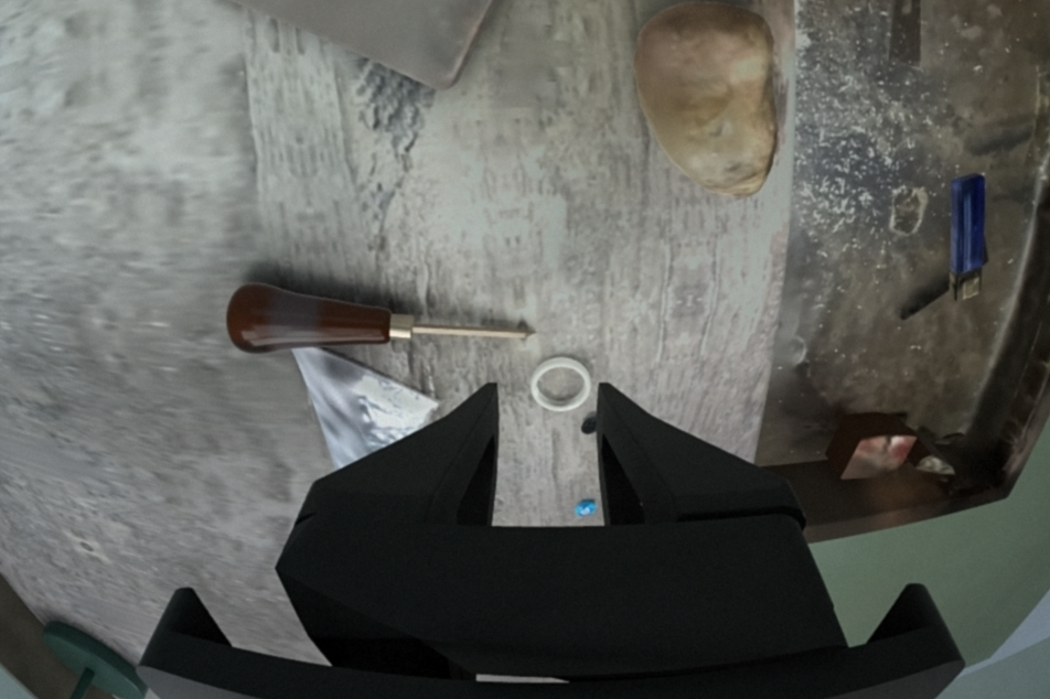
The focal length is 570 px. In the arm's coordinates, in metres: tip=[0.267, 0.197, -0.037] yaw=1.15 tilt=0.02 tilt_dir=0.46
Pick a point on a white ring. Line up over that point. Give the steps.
White ring: pixel (539, 398)
Where the gripper would land: (545, 321)
Error right in the image ~ -0.002 m
Error up in the image ~ -0.029 m
Image right, in the arm's axes = (cos(yaw), sin(yaw)) = (cos(1.15), sin(1.15)) = (0.408, 0.913)
Image up, in the arm's axes = (-sin(yaw), cos(yaw)) = (-0.913, 0.408)
Move = error right * image right + error up * image up = -0.002 * (0.408, 0.913) + (-0.029) * (-0.913, 0.408) = (0.026, -0.014) m
Goal = tip + move = (0.267, 0.197) + (0.026, -0.014) = (0.293, 0.183) m
Length of the move = sqrt(0.026**2 + (-0.014)**2) = 0.030 m
Lined up already (within 0.02 m)? 0.030 >= 0.02, so no
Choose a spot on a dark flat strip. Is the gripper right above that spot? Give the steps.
Dark flat strip: pixel (907, 52)
Where the gripper would land: (545, 321)
Error right in the image ~ 0.194 m
Error up in the image ~ 0.103 m
Image right, in the arm's axes = (cos(yaw), sin(yaw)) = (cos(1.15), sin(1.15)) = (0.408, 0.913)
Image up, in the arm's axes = (-sin(yaw), cos(yaw)) = (-0.913, 0.408)
Move = error right * image right + error up * image up = 0.194 * (0.408, 0.913) + 0.103 * (-0.913, 0.408) = (-0.015, 0.219) m
Goal = tip + move = (0.267, 0.197) + (-0.015, 0.219) = (0.252, 0.416) m
Length of the move = sqrt((-0.015)**2 + 0.219**2) = 0.220 m
Lined up (within 0.02 m)? 0.220 >= 0.02, so no
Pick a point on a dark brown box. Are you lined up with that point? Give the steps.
Dark brown box: pixel (891, 441)
Where the gripper would land: (545, 321)
Error right in the image ~ 0.228 m
Error up in the image ~ -0.132 m
Image right, in the arm's axes = (cos(yaw), sin(yaw)) = (cos(1.15), sin(1.15)) = (0.408, 0.913)
Image up, in the arm's axes = (-sin(yaw), cos(yaw)) = (-0.913, 0.408)
Move = error right * image right + error up * image up = 0.228 * (0.408, 0.913) + (-0.132) * (-0.913, 0.408) = (0.214, 0.154) m
Goal = tip + move = (0.267, 0.197) + (0.214, 0.154) = (0.481, 0.351) m
Length of the move = sqrt(0.214**2 + 0.154**2) = 0.264 m
Lined up (within 0.02 m)? 0.264 >= 0.02, so no
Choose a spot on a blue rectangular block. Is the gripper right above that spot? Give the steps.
Blue rectangular block: pixel (964, 225)
Where the gripper would land: (545, 321)
Error right in the image ~ 0.251 m
Error up in the image ~ 0.010 m
Image right, in the arm's axes = (cos(yaw), sin(yaw)) = (cos(1.15), sin(1.15)) = (0.408, 0.913)
Image up, in the arm's axes = (-sin(yaw), cos(yaw)) = (-0.913, 0.408)
Move = error right * image right + error up * image up = 0.251 * (0.408, 0.913) + 0.010 * (-0.913, 0.408) = (0.093, 0.233) m
Goal = tip + move = (0.267, 0.197) + (0.093, 0.233) = (0.360, 0.430) m
Length of the move = sqrt(0.093**2 + 0.233**2) = 0.251 m
Lined up (within 0.02 m)? 0.251 >= 0.02, so no
